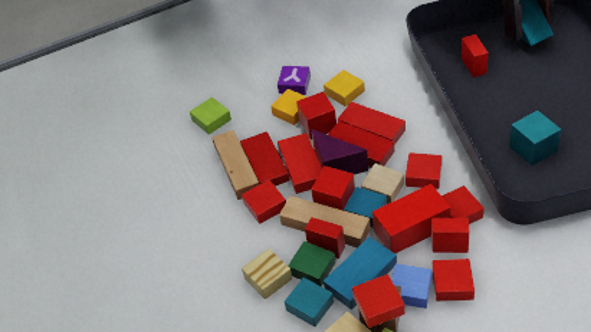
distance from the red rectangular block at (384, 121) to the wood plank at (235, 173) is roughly fifteen centimetres
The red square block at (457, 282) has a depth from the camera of sixty-four centimetres.
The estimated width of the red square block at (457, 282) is three centimetres.
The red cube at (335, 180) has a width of three centimetres.
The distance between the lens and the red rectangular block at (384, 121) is seventy-seven centimetres.
